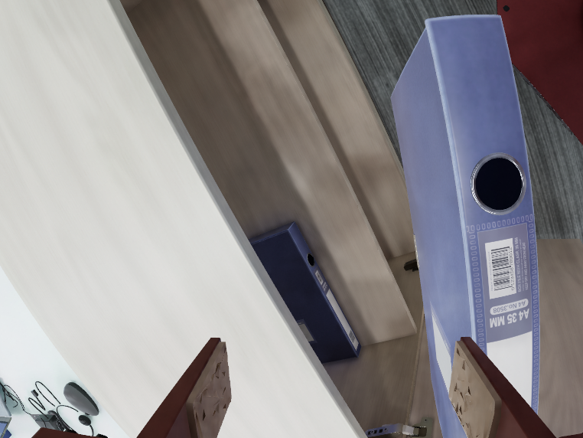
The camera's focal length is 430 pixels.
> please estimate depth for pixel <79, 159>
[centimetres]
Looks like 39.9 cm.
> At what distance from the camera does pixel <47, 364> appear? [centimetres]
The camera is 91.8 cm from pixel <47, 364>.
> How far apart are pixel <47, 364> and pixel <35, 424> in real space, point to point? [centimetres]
~50.0 cm
